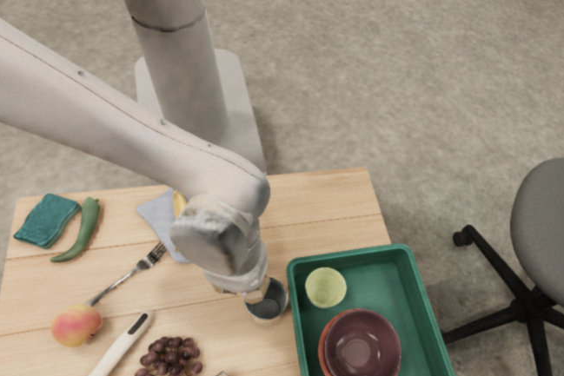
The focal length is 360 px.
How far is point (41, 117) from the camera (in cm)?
32.9
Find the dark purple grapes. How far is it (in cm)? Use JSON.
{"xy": [163, 368], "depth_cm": 63.0}
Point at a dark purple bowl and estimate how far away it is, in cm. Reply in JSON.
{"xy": [361, 345], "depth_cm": 71.7}
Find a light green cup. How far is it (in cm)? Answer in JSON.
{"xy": [323, 284], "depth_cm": 77.3}
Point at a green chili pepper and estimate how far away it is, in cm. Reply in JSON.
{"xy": [85, 229], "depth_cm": 73.5}
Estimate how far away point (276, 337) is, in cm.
71.8
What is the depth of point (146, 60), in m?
0.827
